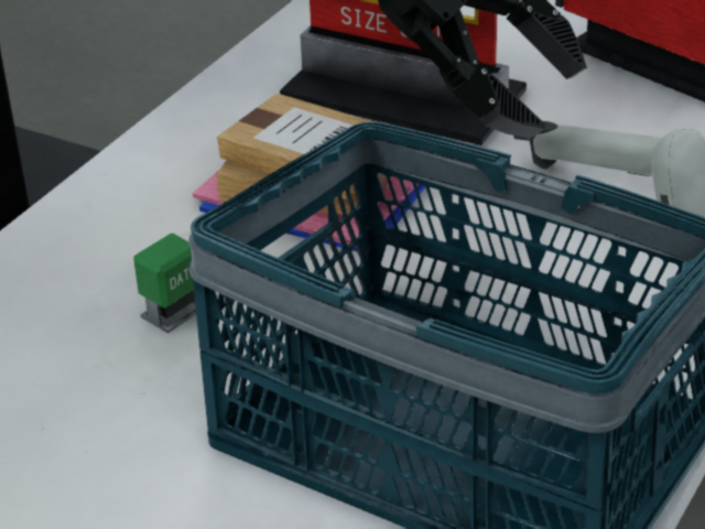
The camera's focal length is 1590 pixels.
Range to the date stamp at x=174, y=287?
1223 mm

How far apart are the spot at pixel x=464, y=268 and the date stamp at x=174, y=287 in real space, point to point?
223 mm

Which has the lower depth value, the spot at pixel x=625, y=402 or the spot at pixel x=79, y=390?
the spot at pixel x=625, y=402

Please tell me the depth of the dark teal crate at x=386, y=409 as seen from the camera.
1025 mm

